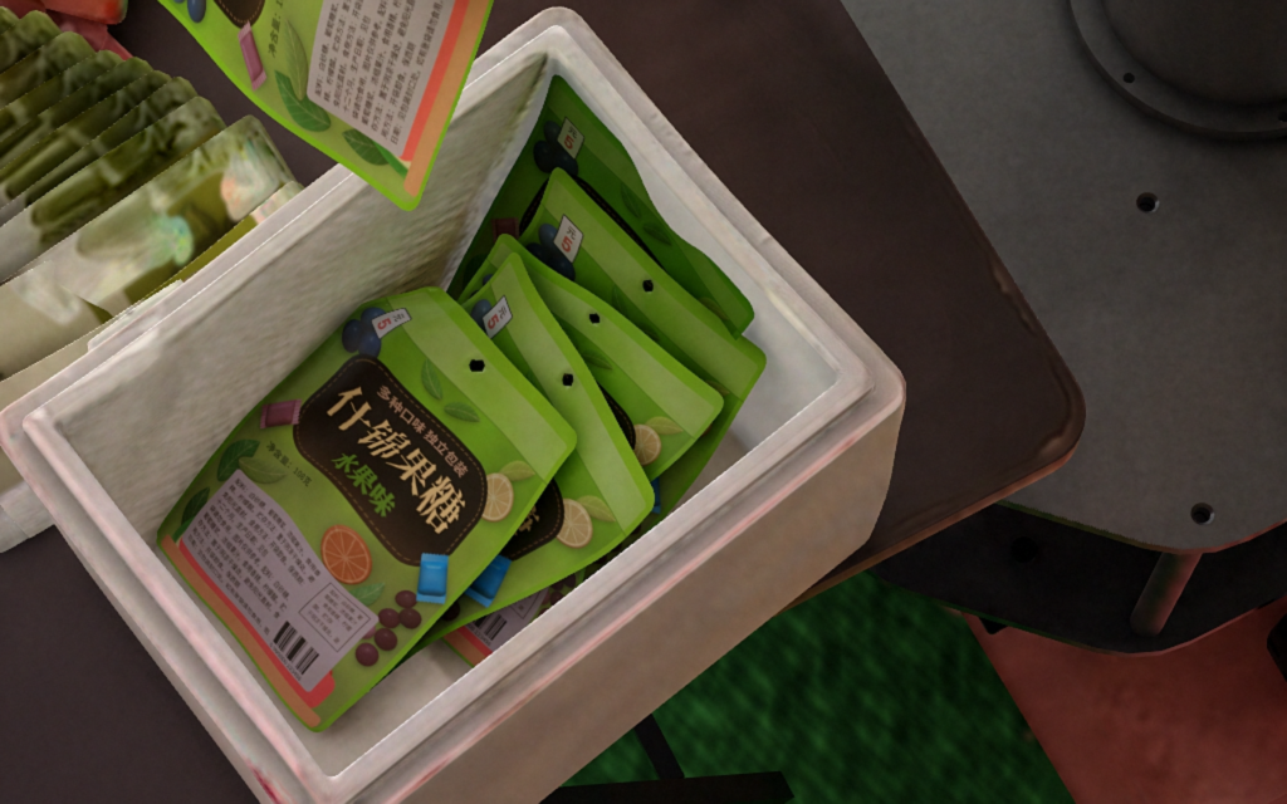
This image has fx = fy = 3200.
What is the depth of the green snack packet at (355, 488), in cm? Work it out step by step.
Actual size ≈ 11.7 cm
Edges: (264, 397), (461, 594)
Size in the image = √((461 − 264)² + (594 − 397)²) = 279 px
Depth = focal length × actual size ÷ size in the image = 3200 × 11.7 ÷ 279 = 134.2 cm
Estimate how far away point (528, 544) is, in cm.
127.3
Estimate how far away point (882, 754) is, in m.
2.057
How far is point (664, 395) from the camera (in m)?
1.246
